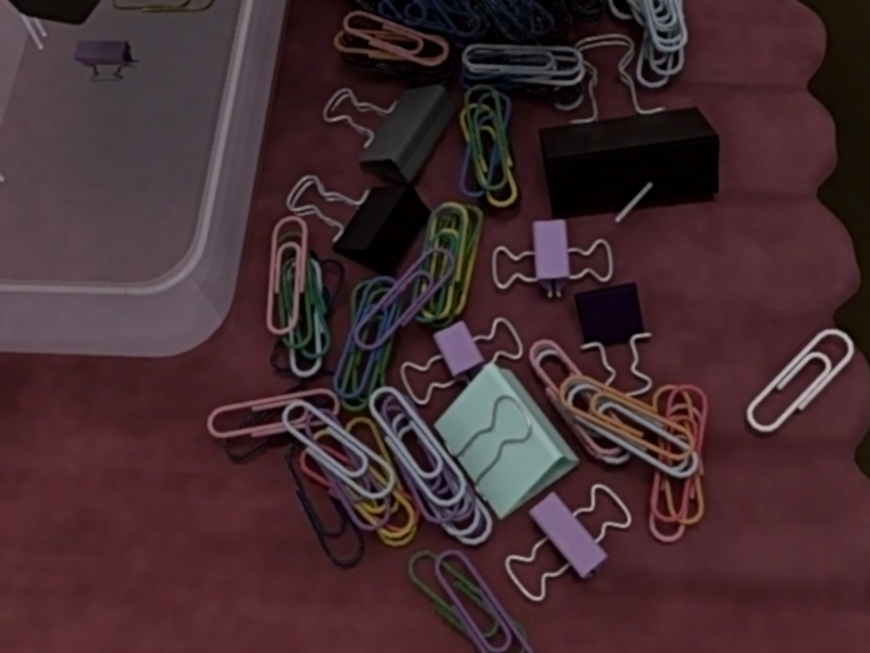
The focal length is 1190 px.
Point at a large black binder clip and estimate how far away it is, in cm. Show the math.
Pixel: (619, 153)
Edge pixels: (540, 140), (702, 113)
Size in the image = √((702 − 540)² + (140 − 113)²) = 164 px
Physical size ≈ 3.9 cm
Distance = focal length × physical size / size in the image = 1190 × 3.9 / 164 = 28.3 cm
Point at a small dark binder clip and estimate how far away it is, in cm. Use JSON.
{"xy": [609, 313], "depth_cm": 26.0}
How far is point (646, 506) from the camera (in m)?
0.245
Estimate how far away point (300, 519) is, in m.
0.251
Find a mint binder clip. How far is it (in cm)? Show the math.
Pixel: (528, 458)
Edge pixels: (463, 391), (539, 491)
Size in the image = √((539 − 463)² + (491 − 391)²) = 126 px
Physical size ≈ 2.6 cm
Distance = focal length × physical size / size in the image = 1190 × 2.6 / 126 = 24.6 cm
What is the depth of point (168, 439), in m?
0.266
